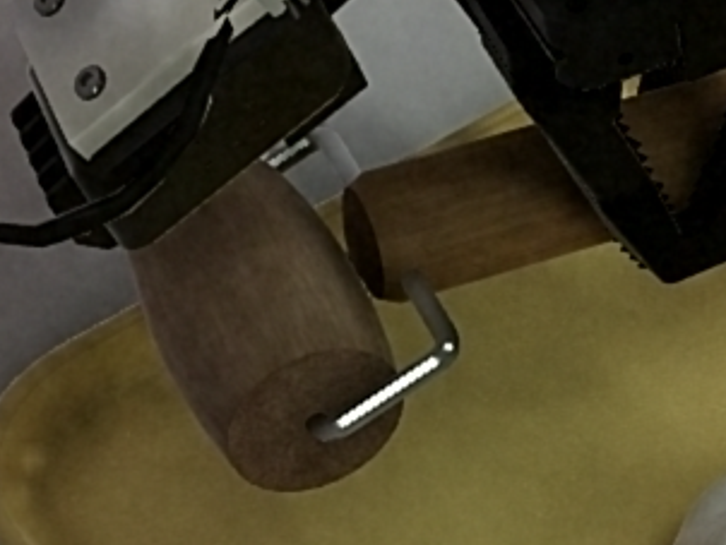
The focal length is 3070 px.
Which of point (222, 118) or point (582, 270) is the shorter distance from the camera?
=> Pretty sure it's point (222, 118).
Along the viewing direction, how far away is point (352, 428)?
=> Maybe 52.0cm.
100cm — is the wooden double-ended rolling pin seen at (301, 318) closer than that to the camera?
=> yes
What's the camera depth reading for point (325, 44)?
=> Roughly 48.2cm from the viewpoint.
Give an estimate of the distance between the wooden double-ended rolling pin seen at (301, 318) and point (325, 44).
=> Straight line: 5.7cm.
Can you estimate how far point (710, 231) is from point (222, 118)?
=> The distance is about 10.4cm.
